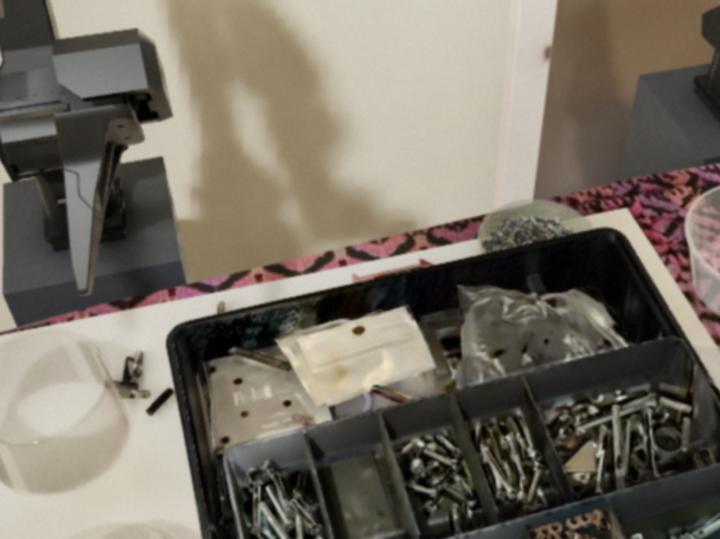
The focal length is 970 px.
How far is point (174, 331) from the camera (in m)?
0.621
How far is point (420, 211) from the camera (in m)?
1.599
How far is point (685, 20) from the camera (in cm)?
144.7
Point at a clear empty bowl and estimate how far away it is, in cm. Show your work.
Position in the image: (46, 404)
Edges: (62, 329), (62, 494)
Size in the image = 494 - 329 = 165 px
True size: about 10.6 cm
Distance from the camera = focal length * true size / size in the image = 970 * 10.6 / 165 = 62.3 cm
